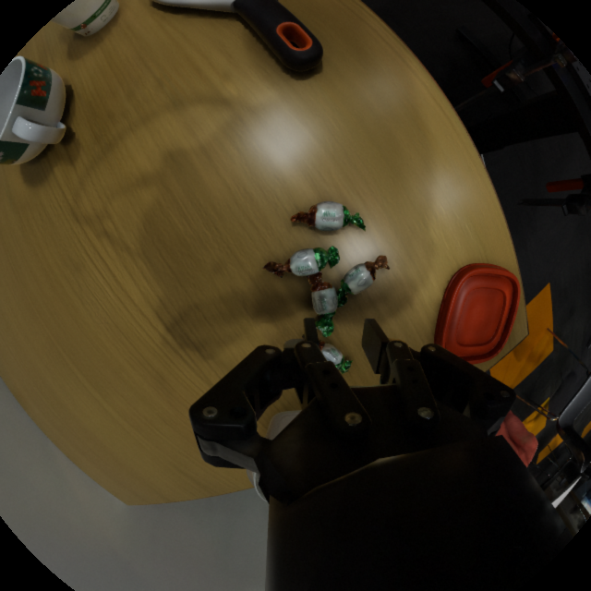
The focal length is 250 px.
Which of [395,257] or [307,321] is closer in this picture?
[307,321]

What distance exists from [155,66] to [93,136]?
3.71 inches

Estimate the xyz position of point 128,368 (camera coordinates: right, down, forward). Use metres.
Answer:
(-0.195, 0.086, 0.245)

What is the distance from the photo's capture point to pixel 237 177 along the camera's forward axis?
18.8 centimetres

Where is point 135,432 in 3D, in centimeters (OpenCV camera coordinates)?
(-23.3, 20.0, 28.1)

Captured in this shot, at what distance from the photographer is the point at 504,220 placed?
196 millimetres

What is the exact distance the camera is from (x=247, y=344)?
0.23 m

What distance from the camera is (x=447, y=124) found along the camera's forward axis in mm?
170

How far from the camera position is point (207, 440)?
7.4cm

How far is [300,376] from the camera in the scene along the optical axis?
0.12 m

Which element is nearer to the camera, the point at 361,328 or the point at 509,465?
the point at 509,465

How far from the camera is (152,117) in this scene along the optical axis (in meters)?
0.17

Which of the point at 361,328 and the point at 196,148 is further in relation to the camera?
the point at 361,328

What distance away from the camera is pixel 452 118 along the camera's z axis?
0.17 metres

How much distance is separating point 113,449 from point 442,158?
0.61m

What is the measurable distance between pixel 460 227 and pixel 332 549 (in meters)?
0.25

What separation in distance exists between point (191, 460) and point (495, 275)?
45.4cm
